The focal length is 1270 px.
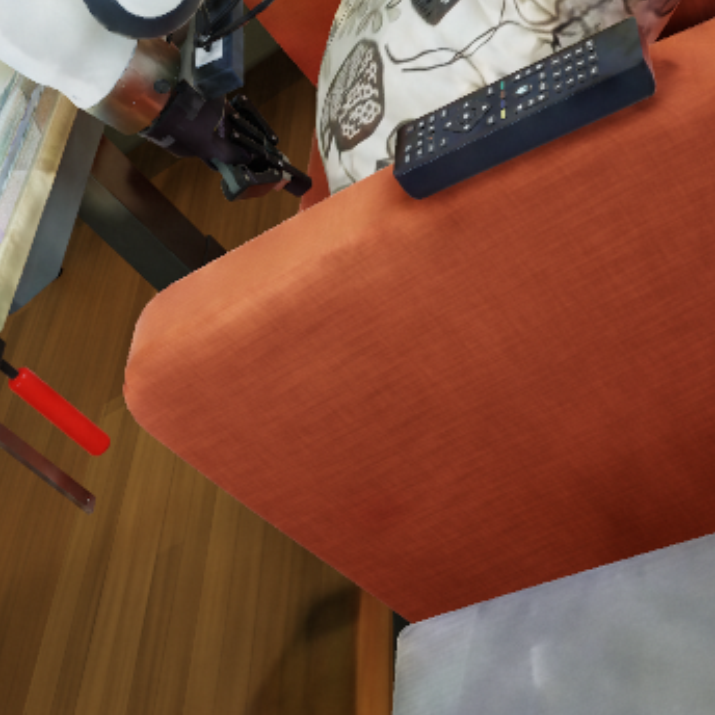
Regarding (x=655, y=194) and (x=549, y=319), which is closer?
(x=655, y=194)

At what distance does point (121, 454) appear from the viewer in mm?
2282

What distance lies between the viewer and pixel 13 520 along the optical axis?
7.833ft

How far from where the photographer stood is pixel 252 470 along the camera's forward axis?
3.081ft

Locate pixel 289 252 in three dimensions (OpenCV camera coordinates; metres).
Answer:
(-0.043, -0.068, 0.815)

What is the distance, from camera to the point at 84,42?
101.4 centimetres

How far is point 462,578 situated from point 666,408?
24.5cm

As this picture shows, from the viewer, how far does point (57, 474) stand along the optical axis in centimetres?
103.5

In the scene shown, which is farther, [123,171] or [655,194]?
[123,171]

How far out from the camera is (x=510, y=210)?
0.758 metres

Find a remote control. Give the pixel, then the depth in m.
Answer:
(526, 107), 0.719 m

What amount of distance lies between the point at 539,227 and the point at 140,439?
5.247 feet

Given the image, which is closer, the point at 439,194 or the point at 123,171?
the point at 439,194

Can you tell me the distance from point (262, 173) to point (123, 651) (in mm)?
1001

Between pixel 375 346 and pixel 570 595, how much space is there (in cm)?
20.7

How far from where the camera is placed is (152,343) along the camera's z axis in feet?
2.815

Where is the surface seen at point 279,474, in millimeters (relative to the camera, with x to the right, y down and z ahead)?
(-57, 86, 941)

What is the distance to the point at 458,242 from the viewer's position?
776 millimetres
